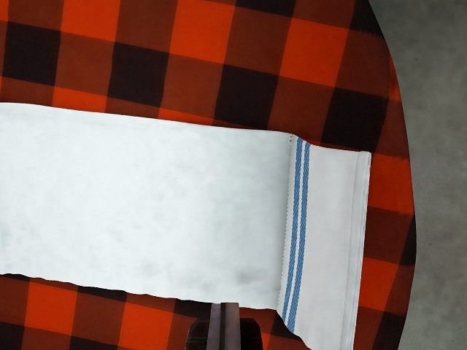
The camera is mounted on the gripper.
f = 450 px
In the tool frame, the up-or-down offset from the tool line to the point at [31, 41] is 4 inches up.
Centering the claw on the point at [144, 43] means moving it 2 inches left and 4 inches up.
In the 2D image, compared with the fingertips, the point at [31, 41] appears higher.
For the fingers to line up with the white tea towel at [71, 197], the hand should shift 5 inches left.
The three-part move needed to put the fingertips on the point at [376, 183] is 4 inches right, 0 inches up and 7 inches forward.
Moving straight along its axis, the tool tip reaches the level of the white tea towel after 8 inches.
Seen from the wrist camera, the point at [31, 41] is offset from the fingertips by 6 inches left.
